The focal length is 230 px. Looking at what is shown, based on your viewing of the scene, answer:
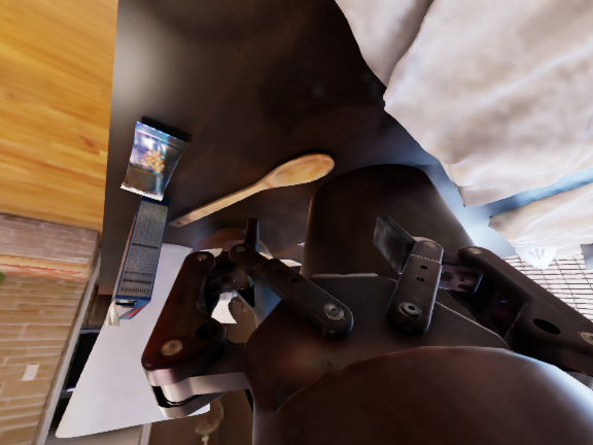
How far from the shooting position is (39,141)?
3.549 ft

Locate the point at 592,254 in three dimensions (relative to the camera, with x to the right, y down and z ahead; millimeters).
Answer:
(585, 64, 539)

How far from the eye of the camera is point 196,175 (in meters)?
0.280

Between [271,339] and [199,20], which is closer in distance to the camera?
[271,339]

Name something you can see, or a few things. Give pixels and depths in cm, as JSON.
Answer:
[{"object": "metal spatula", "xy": [589, 255], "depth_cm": 54.2}, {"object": "wooden utensil", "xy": [307, 172], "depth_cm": 28.4}, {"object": "upright box", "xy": [147, 218], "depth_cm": 29.0}, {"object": "blue packet", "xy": [152, 156], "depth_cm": 21.6}]

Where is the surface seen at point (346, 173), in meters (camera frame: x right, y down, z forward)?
(0.058, -0.062, 0.297)

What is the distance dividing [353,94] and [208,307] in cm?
19.8

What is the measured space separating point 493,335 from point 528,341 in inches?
0.44

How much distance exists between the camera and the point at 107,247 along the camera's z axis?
0.492 meters

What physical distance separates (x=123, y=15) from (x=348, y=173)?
24.5cm

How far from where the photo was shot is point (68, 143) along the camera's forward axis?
3.657 ft

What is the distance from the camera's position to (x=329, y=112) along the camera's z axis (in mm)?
215

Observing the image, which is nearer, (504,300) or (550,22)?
(504,300)

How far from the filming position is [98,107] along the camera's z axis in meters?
0.953

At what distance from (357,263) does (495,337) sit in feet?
0.486

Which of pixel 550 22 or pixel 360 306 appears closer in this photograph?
pixel 360 306

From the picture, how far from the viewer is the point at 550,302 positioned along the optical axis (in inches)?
3.64

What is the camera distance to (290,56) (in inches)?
6.56
